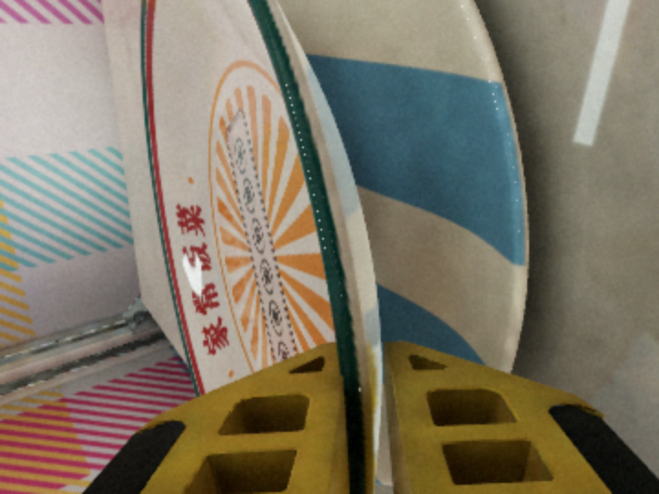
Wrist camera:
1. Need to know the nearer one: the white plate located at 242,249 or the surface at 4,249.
The white plate located at 242,249 is nearer.
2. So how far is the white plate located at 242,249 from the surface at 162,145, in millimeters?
Straight line: 71 mm.
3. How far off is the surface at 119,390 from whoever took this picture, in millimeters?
Roughly 430 mm.
